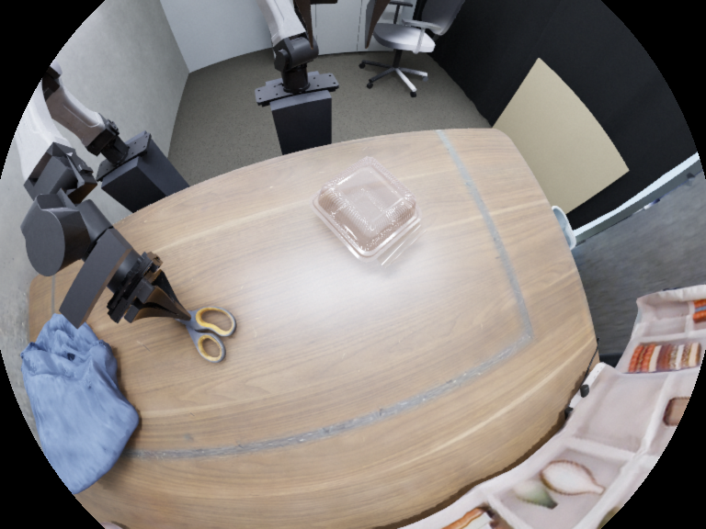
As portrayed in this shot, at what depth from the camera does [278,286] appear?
0.36 meters

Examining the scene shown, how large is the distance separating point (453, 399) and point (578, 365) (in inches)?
12.85

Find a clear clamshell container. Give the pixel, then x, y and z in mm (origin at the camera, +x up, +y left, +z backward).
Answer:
(354, 199), at (82, -2, -311)

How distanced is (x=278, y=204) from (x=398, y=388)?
34.4cm

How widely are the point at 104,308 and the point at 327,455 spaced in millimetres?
498

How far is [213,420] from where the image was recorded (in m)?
0.29

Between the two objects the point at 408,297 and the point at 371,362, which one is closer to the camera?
the point at 371,362

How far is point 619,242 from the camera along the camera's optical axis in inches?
35.92

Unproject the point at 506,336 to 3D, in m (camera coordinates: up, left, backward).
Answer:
(-0.123, -0.260, -0.359)

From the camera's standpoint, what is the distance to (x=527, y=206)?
43.8 centimetres

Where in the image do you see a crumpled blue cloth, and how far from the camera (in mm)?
(89, 369), 212 mm

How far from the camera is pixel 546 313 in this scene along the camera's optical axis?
374 mm

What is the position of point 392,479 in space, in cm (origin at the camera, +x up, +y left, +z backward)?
(-33.5, -6.1, -28.4)

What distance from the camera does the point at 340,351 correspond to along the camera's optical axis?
339 mm

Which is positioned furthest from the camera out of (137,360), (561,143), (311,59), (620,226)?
(561,143)

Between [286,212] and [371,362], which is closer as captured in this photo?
[371,362]

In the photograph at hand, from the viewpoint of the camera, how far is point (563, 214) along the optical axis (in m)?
1.06

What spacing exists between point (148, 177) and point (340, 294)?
582 millimetres

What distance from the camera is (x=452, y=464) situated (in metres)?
0.29
